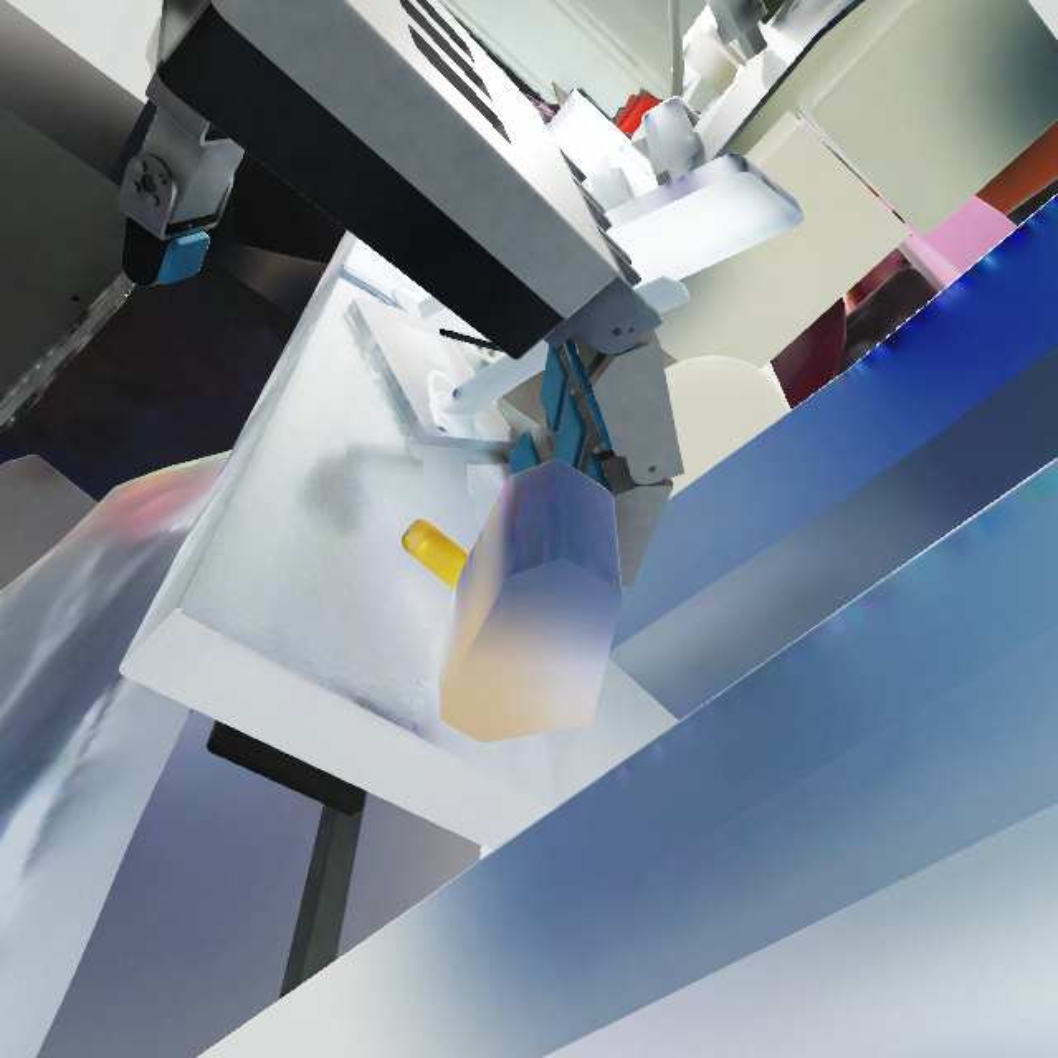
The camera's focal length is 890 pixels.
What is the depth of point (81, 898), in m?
0.339
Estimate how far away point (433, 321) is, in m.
0.426
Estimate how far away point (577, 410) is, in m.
0.339
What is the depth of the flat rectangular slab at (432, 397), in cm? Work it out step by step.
Actual size ≈ 6.0 cm
Endpoints: (421, 444), (448, 330)
Size in pixels = √((448 - 421)² + (444 - 330)²) = 117 px
Distance from the camera = focal length × actual size / size in pixels = 890 × 6.0 / 117 = 45.6 cm
